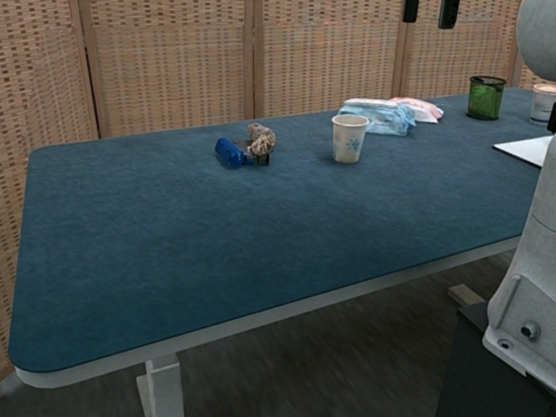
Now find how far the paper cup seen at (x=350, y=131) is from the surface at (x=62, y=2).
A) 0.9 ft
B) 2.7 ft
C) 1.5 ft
B
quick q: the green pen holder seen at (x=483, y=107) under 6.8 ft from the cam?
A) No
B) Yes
B
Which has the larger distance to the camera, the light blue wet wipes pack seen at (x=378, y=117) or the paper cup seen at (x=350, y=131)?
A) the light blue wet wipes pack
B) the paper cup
A
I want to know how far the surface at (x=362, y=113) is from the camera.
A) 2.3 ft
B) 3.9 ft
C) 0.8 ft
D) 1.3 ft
B
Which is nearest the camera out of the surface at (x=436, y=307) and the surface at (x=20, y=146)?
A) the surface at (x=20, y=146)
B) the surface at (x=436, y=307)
A
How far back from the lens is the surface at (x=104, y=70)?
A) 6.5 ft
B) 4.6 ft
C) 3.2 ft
B
